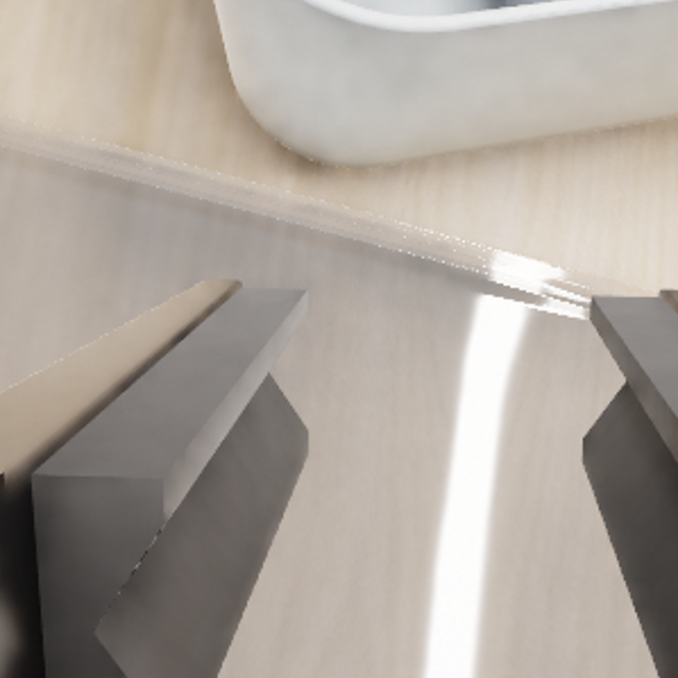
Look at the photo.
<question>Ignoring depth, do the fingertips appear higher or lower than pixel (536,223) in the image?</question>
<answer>lower</answer>
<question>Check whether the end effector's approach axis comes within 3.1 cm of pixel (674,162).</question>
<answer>nope</answer>
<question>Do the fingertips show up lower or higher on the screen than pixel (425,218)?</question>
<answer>lower</answer>
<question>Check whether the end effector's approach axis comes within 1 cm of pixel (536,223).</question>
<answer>nope</answer>
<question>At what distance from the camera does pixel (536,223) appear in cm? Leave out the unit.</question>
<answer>26</answer>
